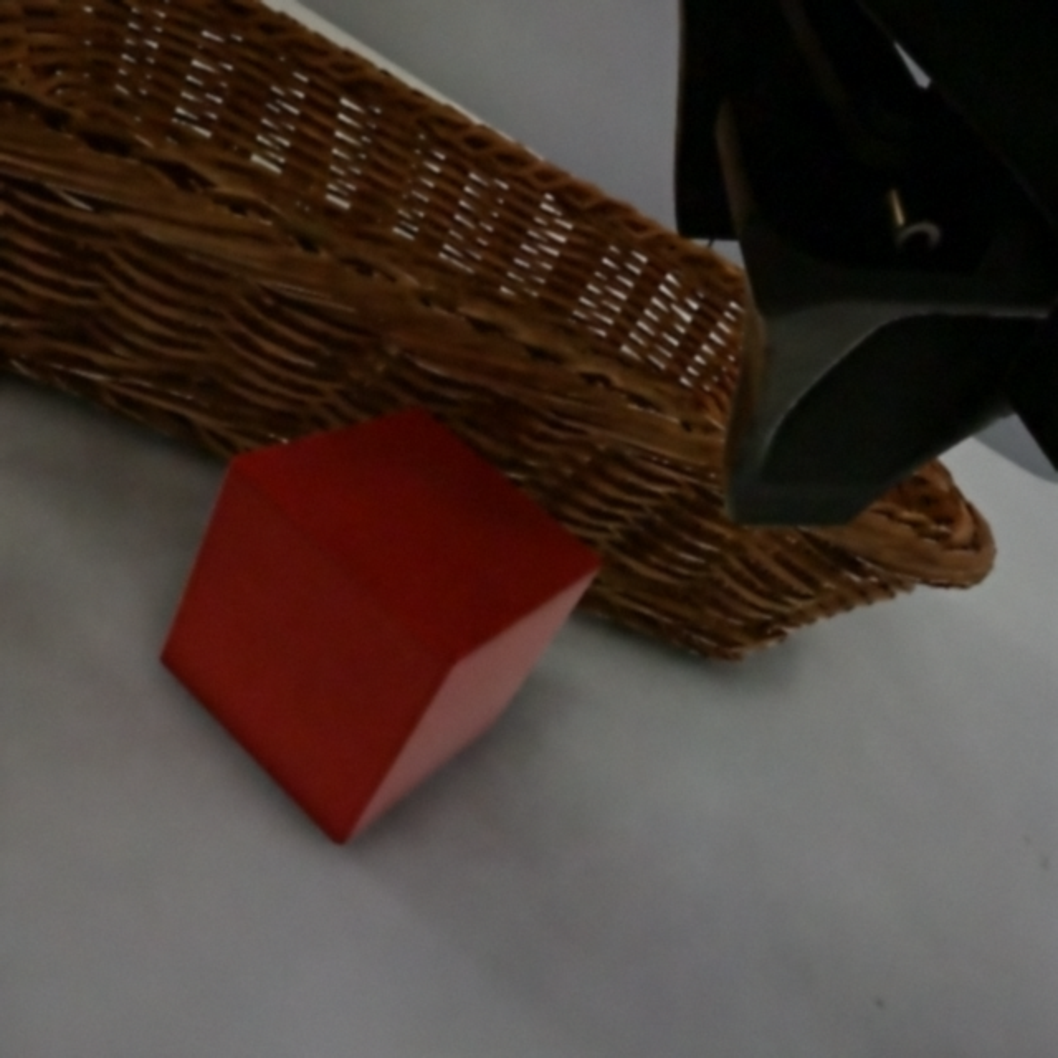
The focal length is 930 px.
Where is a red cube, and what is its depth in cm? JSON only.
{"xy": [359, 586], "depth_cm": 13.8}
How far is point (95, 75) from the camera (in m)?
0.297
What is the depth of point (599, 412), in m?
0.184
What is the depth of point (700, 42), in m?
0.156
